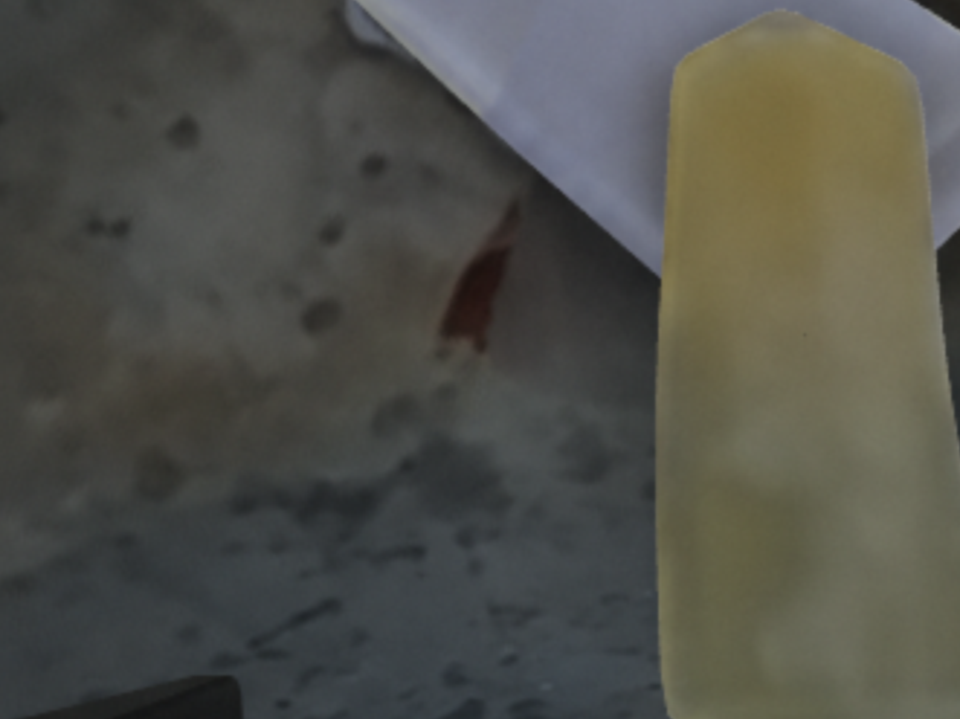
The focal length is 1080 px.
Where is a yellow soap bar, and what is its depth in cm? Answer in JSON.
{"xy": [810, 624], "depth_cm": 11.9}
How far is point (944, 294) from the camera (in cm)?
17.7
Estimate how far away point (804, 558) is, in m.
0.12
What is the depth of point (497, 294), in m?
0.17
